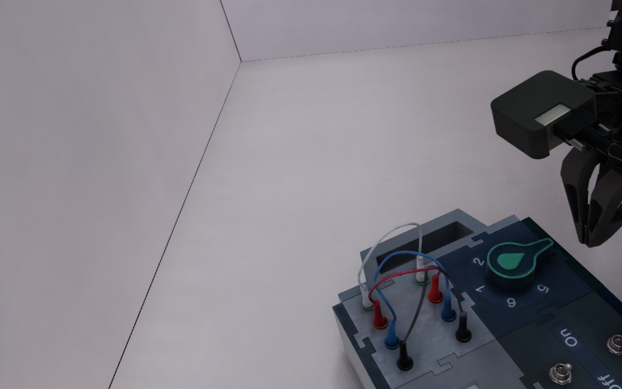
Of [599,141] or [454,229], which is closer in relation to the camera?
[599,141]

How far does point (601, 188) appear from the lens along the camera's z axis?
407 mm

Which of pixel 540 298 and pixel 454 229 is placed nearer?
pixel 540 298

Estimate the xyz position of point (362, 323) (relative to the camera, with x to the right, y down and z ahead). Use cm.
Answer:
(4.8, 11.8, 50.2)

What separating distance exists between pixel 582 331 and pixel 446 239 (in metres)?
0.164

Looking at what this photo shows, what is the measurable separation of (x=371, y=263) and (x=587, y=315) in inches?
7.73

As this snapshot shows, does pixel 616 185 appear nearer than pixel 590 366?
Yes

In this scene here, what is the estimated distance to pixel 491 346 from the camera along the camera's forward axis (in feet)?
1.512

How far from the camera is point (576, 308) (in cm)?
47.1

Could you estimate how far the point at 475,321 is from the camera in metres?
0.481

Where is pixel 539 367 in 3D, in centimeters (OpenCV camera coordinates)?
(18.3, 13.9, 44.0)

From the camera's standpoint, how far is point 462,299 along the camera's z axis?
499 mm

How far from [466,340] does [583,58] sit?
0.796ft

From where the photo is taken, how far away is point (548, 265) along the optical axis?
0.508 meters

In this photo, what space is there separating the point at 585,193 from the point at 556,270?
0.100 m

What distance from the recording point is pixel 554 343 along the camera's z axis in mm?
453

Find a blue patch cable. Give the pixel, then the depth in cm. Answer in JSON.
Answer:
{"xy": [373, 283], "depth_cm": 46.2}

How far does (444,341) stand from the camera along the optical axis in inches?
18.62
